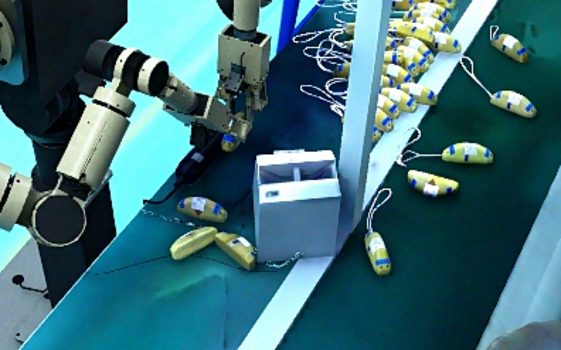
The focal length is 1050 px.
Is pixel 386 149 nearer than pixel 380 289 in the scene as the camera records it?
No

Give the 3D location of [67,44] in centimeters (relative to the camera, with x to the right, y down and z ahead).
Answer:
(-35.3, -21.6, 171.8)

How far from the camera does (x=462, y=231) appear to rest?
6.048 feet

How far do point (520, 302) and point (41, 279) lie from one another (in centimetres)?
116.9

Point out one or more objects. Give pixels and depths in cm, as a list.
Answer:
- white dispenser (291, 189): 170.4 cm
- pale post (374, 19): 153.9 cm

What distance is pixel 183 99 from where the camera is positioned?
1.61 meters

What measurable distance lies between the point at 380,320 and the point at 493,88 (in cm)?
67.2

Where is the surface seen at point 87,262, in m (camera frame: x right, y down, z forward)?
(-0.389, 0.177, 2.092)

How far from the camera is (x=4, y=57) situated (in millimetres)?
1594

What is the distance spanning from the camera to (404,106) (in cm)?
206.9

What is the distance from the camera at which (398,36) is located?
2260 millimetres

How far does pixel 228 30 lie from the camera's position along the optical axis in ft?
5.82

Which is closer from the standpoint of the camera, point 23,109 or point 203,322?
point 203,322

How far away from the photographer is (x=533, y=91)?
214.2 cm

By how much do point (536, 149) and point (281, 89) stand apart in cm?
51.4

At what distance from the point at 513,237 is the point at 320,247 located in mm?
342

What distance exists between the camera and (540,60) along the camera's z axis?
2.22 meters

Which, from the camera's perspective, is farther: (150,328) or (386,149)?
(386,149)
